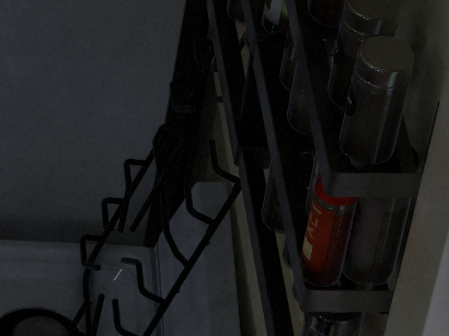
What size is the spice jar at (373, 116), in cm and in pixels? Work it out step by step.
Real size ≈ 10.2 cm
Endpoints: (364, 164), (389, 36)
Size in pixels = √((389 - 364)² + (164 - 36)²) = 130 px
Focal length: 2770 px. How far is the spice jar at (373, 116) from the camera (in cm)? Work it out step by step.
Depth = focal length · real size / size in pixels = 2770 · 10.2 / 130 = 217.3 cm
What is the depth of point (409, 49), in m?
2.067
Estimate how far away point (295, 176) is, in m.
2.294
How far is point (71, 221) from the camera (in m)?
3.136
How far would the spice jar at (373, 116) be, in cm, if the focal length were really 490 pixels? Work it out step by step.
Depth = focal length · real size / size in pixels = 490 · 10.2 / 130 = 38.4 cm
